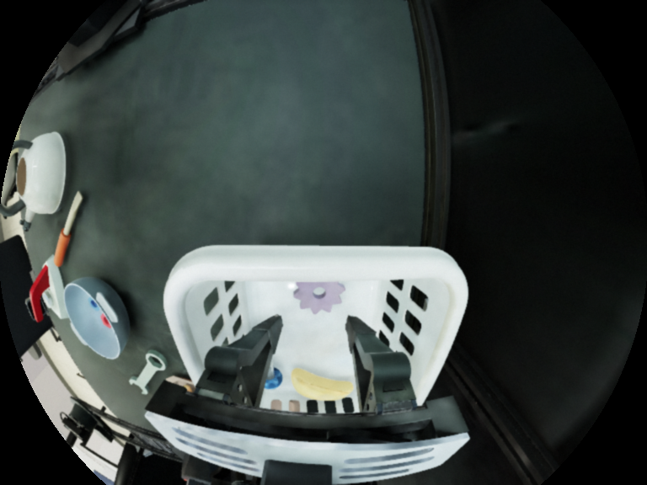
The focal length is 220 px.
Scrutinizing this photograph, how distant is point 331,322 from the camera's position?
24.8cm

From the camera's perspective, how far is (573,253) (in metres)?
0.074

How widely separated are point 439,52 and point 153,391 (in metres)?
0.676

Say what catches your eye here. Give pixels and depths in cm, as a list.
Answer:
- grey bowl (93,336): 18.9 cm
- purple gear (312,301): 22.7 cm
- pale green toy (150,372): 24.4 cm
- yellow toy (323,391): 24.9 cm

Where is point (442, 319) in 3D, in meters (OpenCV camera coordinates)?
(0.086, 0.056, 0.139)

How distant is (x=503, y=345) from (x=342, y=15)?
360mm

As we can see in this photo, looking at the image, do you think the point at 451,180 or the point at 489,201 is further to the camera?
the point at 451,180

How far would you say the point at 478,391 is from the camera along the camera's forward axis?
0.126 meters

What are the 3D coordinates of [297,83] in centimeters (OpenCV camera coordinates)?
(-2.5, -15.3, 17.8)

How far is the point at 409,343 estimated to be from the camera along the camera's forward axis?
27.5cm

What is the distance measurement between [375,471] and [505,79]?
0.265 m

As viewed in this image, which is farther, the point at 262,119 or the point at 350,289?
the point at 350,289

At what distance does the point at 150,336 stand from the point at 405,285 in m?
0.341

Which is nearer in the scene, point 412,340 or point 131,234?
point 412,340

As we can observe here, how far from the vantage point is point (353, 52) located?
17.2cm

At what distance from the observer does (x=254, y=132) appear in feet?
0.616

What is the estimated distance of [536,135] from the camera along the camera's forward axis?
0.300 ft

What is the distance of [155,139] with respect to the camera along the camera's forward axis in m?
0.173
